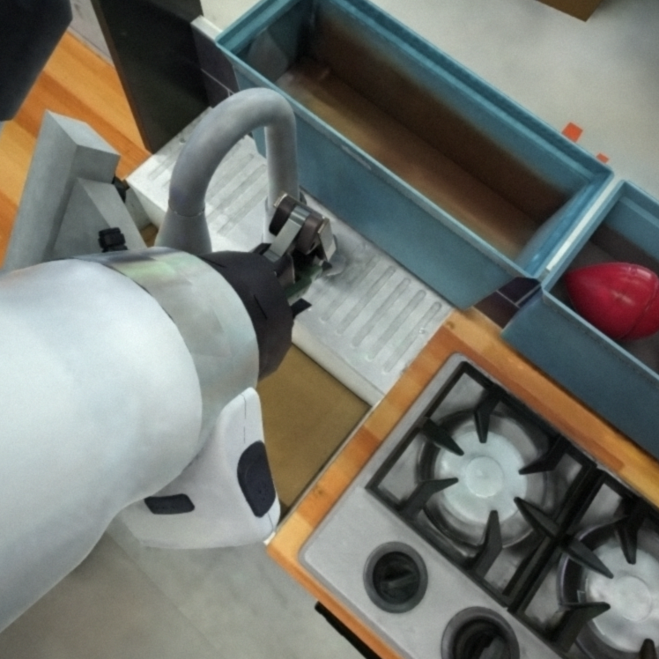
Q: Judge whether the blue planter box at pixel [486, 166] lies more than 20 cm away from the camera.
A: yes
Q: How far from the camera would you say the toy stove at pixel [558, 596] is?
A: Somewhere near 38 cm.
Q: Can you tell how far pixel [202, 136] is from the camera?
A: Roughly 25 cm from the viewpoint.
